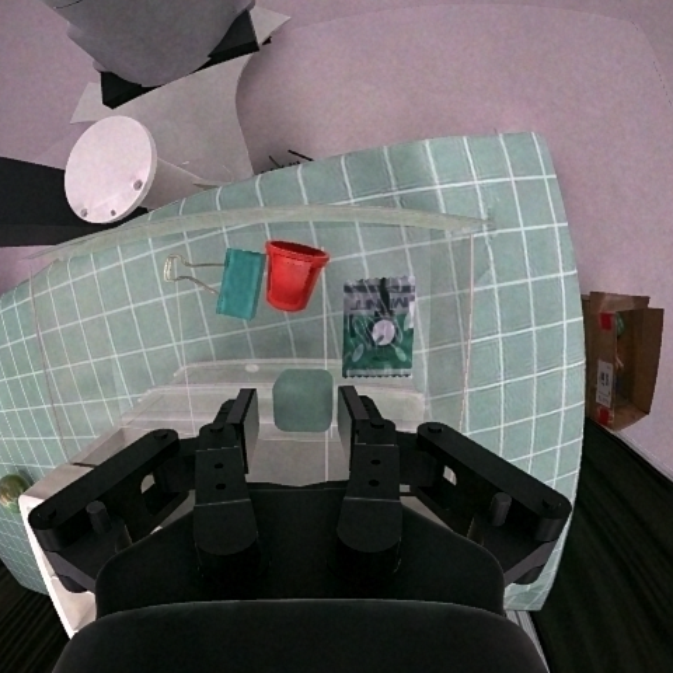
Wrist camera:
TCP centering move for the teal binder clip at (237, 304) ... left: 3.0cm, then up: 4.3cm
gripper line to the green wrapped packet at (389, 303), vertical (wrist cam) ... up: 4.5cm
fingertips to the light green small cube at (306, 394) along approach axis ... 0.8cm
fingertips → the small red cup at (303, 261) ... 6.5cm
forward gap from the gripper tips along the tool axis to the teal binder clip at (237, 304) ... 3.1cm
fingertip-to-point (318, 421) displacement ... right: 1.0cm, then down: 0.8cm, then forward: 0.7cm
